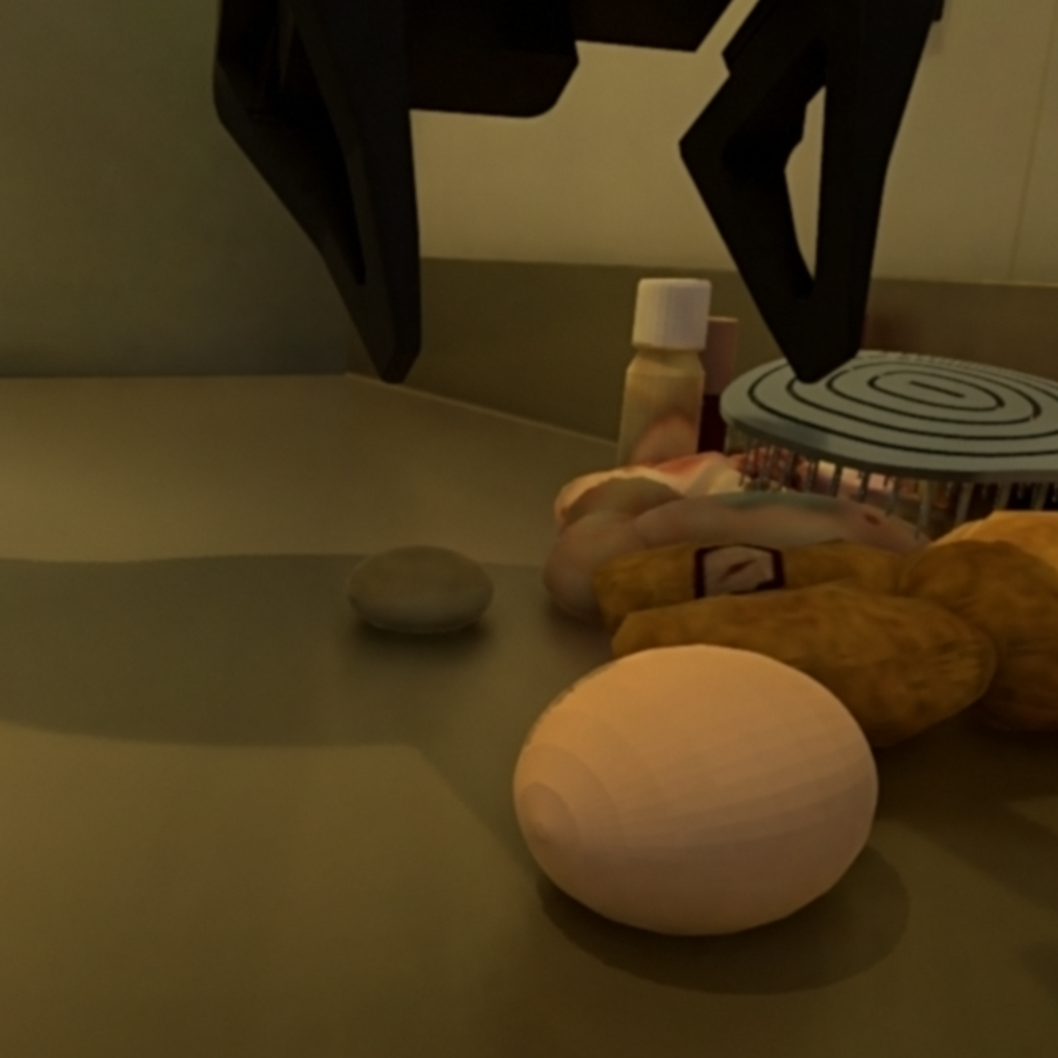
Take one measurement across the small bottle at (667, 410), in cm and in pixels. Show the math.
Actual size ≈ 3.0 cm
Edges: (622, 406), (700, 414)
Apparent size = √((700 − 622)² + (414 − 406)²) = 78 px
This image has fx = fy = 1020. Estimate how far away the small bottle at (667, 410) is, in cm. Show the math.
Distance = focal length × actual size ÷ apparent size = 1020 × 3.0 ÷ 78 = 39.2 cm
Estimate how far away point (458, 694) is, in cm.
22.4
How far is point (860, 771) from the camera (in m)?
0.147
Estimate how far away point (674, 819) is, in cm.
13.3
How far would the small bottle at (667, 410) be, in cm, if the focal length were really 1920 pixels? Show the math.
Distance = focal length × actual size ÷ apparent size = 1920 × 3.0 ÷ 78 = 73.8 cm
